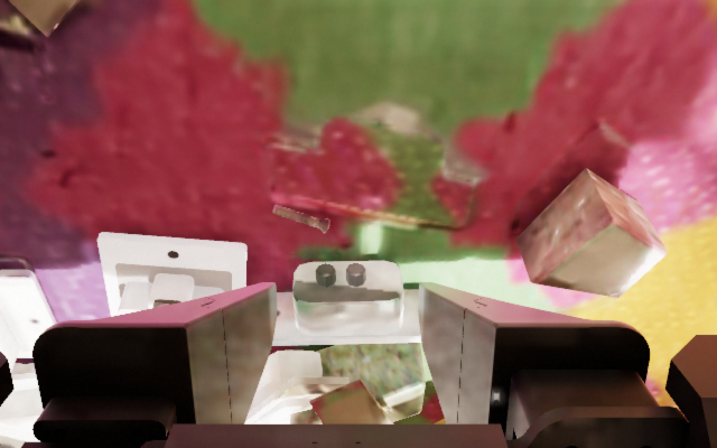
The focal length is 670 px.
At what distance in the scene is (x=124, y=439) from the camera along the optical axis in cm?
12.3

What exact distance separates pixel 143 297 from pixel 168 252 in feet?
0.053

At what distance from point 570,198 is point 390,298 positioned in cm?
5.9

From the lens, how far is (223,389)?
0.478 ft

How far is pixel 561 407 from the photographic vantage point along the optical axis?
0.377 ft

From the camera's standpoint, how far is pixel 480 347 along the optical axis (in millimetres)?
133

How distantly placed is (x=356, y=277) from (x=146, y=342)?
0.281 feet

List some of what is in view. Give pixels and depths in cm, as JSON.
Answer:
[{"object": "glossy block", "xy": [589, 258], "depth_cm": 18.3}, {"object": "screw", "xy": [283, 211], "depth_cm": 19.5}]

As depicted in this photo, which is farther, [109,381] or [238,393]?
[238,393]

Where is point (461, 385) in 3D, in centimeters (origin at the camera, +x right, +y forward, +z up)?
(2.3, 14.8, -3.6)

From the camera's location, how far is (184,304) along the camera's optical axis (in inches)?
5.85

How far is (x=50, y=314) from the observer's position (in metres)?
0.225

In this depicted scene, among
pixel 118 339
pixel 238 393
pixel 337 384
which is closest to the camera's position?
pixel 118 339

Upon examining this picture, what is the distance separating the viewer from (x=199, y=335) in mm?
130

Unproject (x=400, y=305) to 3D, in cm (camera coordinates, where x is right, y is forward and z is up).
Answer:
(1.2, 20.0, -2.4)

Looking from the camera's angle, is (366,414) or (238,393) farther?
(366,414)

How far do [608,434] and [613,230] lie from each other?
0.078 meters

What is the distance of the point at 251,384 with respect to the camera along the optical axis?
0.550ft
